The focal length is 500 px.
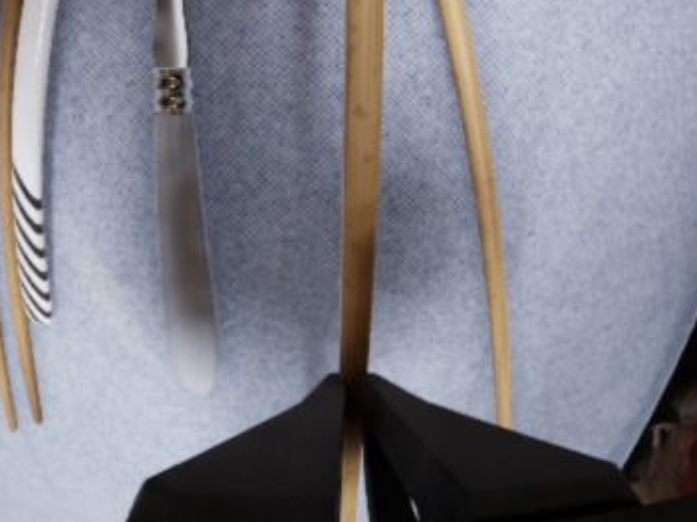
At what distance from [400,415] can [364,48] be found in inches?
2.25

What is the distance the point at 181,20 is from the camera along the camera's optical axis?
0.107 m

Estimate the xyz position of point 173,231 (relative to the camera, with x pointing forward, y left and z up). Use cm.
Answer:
(13.1, 4.8, 0.9)

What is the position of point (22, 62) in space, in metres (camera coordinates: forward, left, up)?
(0.104, 0.084, 0.054)

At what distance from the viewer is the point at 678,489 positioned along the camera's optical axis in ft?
2.061

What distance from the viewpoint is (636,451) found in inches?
29.54

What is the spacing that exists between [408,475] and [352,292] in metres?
0.041

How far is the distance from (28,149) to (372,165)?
0.323ft

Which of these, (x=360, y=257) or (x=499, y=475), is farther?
(x=360, y=257)

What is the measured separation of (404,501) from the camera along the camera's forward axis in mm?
92

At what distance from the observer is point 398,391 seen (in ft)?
0.293

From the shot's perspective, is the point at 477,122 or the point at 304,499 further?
the point at 477,122

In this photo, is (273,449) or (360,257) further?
(360,257)

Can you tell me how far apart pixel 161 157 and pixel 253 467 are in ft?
0.318

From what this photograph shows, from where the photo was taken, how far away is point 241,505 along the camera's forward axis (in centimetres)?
3.9

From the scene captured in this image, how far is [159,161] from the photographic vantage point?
12.2 cm

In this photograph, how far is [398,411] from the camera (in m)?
0.073
